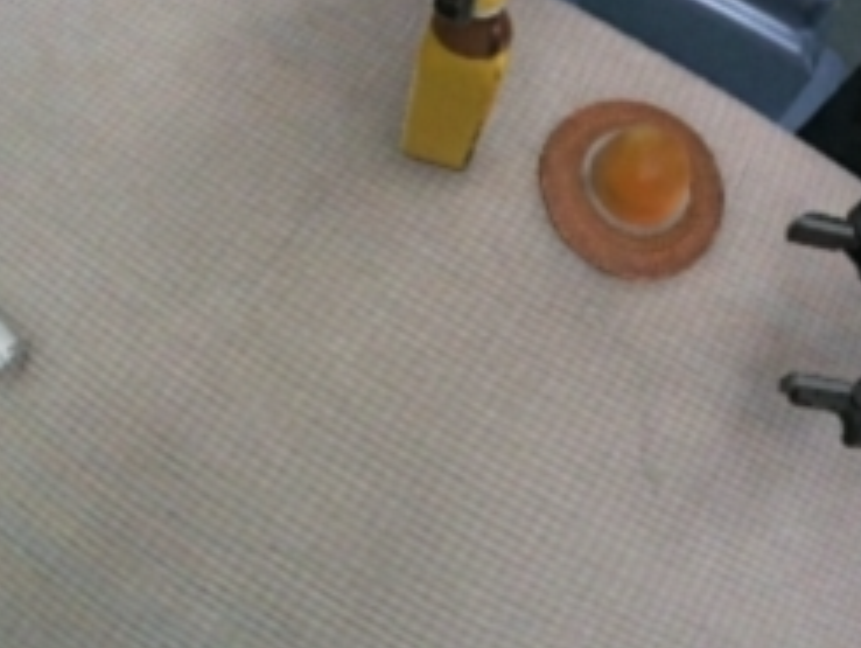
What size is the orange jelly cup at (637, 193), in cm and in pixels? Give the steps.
Actual size: about 8.7 cm
Edge pixels: (637, 122), (637, 233)
Apparent size = 233 - 122 = 111 px
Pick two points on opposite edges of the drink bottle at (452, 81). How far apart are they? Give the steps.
Actual size: about 5.8 cm
Edge pixels: (413, 72), (500, 93)
Apparent size = sqrt((500 - 413)^2 + (93 - 72)^2) = 89 px
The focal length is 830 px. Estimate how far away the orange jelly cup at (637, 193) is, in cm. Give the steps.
Distance from the camera = focal length * actual size / apparent size = 830 * 8.7 / 111 = 65.1 cm
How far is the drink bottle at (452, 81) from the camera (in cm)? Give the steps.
Distance from the camera = focal length * actual size / apparent size = 830 * 5.8 / 89 = 54.1 cm
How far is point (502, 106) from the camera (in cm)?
67.2
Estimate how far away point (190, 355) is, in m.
0.58
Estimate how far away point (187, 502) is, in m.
0.54
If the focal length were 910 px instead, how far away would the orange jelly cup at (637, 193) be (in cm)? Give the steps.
Distance from the camera = focal length * actual size / apparent size = 910 * 8.7 / 111 = 71.3 cm
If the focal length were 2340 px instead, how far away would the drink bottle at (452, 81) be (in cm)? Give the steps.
Distance from the camera = focal length * actual size / apparent size = 2340 * 5.8 / 89 = 152.5 cm
